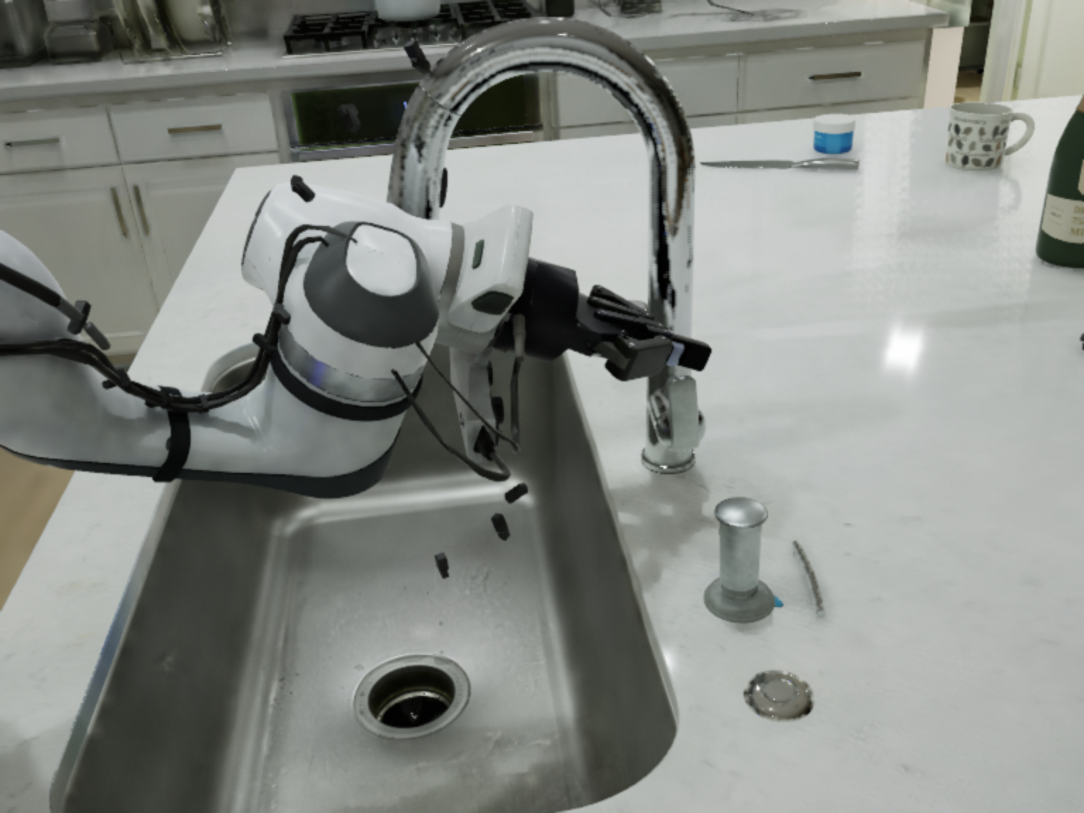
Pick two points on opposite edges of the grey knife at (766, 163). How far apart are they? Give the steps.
True span ≈ 26.1 cm
Endpoints: (701, 163), (859, 163)
Apparent span = 859 − 701 = 158 px
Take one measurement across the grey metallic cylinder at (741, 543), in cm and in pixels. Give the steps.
True span ≈ 7.0 cm
Endpoints: (741, 496), (741, 591)
Apparent span = 591 − 496 = 95 px
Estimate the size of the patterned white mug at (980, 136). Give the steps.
True span ≈ 12.6 cm
Endpoints: (947, 133), (1027, 141)
Apparent span = √((1027 − 947)² + (141 − 133)²) = 80 px
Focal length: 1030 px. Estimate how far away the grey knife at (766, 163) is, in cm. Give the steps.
Distance = focal length × true span / apparent span = 1030 × 26.1 / 158 = 170.1 cm
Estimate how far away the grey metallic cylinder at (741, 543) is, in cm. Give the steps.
Distance = focal length × true span / apparent span = 1030 × 7.0 / 95 = 75.9 cm
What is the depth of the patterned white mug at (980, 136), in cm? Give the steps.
Distance = focal length × true span / apparent span = 1030 × 12.6 / 80 = 162.2 cm
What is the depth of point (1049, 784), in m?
0.613
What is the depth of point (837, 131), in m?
1.768
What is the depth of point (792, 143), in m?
1.871
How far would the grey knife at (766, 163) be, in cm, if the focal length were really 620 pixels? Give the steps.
Distance = focal length × true span / apparent span = 620 × 26.1 / 158 = 102.4 cm
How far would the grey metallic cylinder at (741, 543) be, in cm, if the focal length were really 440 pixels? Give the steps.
Distance = focal length × true span / apparent span = 440 × 7.0 / 95 = 32.4 cm
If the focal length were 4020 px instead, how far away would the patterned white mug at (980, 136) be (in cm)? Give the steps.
Distance = focal length × true span / apparent span = 4020 × 12.6 / 80 = 633.1 cm
